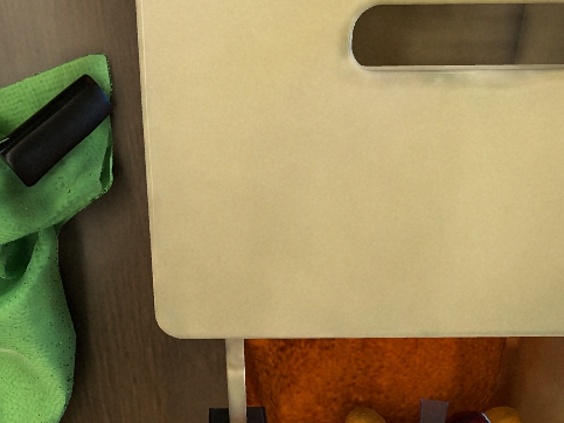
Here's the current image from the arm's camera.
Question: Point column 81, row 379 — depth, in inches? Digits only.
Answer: 10.4

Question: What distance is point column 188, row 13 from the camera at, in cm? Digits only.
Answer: 10.4

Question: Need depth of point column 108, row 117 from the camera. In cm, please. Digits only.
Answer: 21.4

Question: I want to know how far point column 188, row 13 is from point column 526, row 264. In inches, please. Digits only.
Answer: 3.9

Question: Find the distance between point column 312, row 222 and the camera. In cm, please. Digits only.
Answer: 12.5

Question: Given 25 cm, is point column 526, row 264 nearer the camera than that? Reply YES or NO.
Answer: YES.

